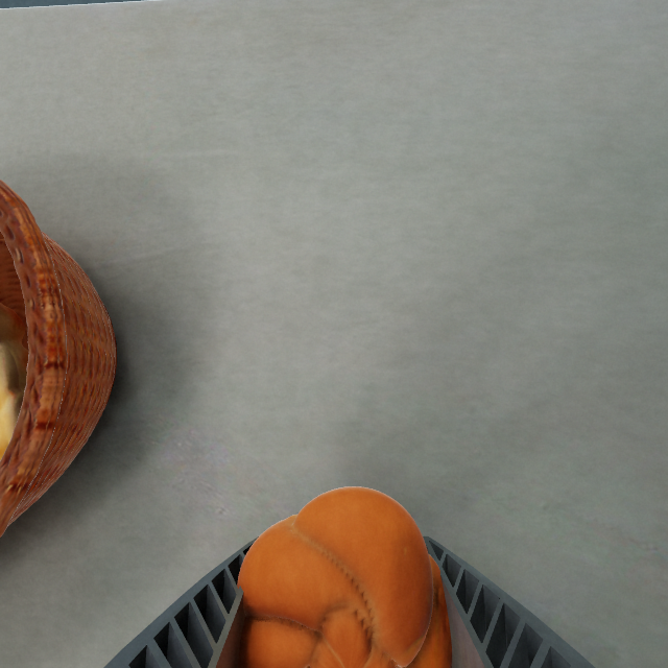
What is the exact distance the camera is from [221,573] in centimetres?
10.3

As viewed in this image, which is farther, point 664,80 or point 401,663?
point 664,80

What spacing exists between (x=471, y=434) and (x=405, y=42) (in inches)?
11.15

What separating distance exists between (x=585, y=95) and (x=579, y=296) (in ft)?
0.482

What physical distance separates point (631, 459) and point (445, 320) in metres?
0.139

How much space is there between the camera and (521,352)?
0.584 ft

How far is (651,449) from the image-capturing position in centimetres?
16.9

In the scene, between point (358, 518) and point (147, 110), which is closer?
point (358, 518)

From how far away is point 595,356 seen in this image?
0.579 feet

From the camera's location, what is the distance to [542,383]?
0.176m

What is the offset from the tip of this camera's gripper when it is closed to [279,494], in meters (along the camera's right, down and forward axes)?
(-0.038, -0.004, 0.050)

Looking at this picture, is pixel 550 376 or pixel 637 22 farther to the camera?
pixel 637 22

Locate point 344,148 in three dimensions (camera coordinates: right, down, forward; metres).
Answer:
(0.008, -0.132, 0.197)

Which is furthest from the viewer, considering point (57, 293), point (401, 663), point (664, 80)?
point (664, 80)

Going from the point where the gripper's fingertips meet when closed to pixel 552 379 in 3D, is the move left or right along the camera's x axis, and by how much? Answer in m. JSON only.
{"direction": "right", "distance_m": 0.135}

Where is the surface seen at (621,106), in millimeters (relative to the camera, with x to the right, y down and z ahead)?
(202, -160, 195)

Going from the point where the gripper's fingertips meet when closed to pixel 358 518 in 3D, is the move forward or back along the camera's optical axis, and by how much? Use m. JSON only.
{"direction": "back", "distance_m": 0.027}

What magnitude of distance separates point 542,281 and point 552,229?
1.47 inches

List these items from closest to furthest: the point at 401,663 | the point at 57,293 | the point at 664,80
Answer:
the point at 401,663 → the point at 57,293 → the point at 664,80

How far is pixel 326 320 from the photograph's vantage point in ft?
0.604

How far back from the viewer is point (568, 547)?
0.165m

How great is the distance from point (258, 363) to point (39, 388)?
99mm

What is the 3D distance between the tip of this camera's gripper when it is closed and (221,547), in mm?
91

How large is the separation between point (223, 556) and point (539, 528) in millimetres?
192

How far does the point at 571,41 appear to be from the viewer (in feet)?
0.662

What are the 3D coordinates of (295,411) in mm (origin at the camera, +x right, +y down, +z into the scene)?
(-24, 50, 178)

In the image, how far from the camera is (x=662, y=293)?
0.180 m
